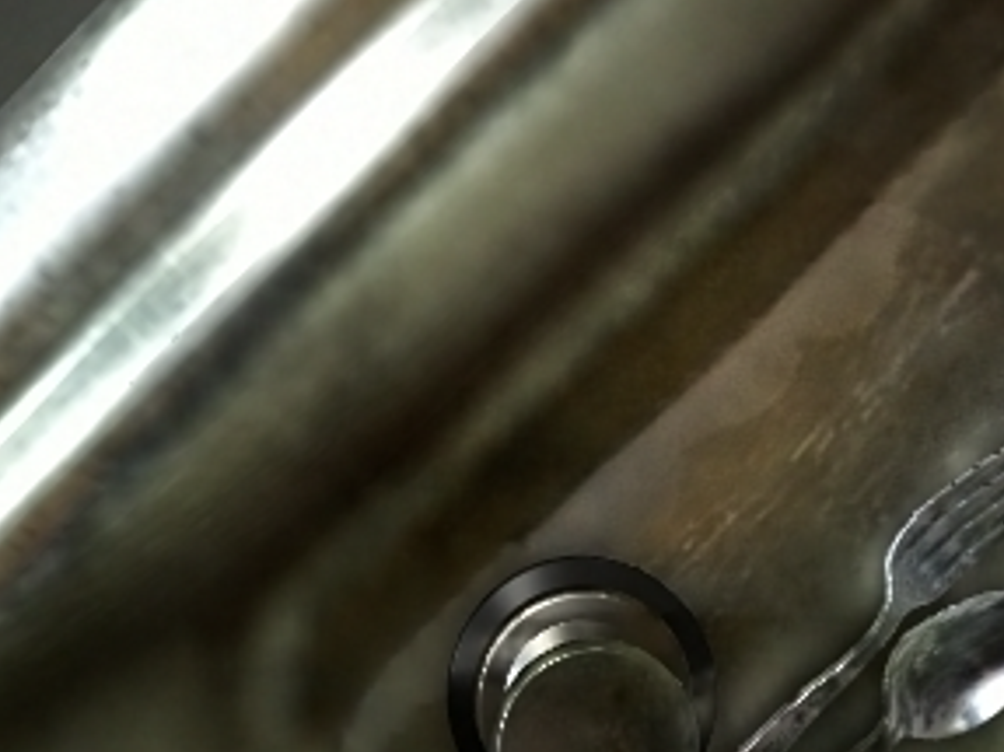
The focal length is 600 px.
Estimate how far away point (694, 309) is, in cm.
18.5
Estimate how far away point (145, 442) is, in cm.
6.2
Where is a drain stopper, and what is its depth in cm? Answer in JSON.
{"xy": [610, 683], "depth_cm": 14.8}
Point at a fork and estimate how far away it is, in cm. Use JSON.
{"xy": [914, 582], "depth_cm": 18.2}
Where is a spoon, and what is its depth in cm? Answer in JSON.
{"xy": [974, 676], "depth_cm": 18.5}
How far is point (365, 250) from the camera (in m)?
0.06
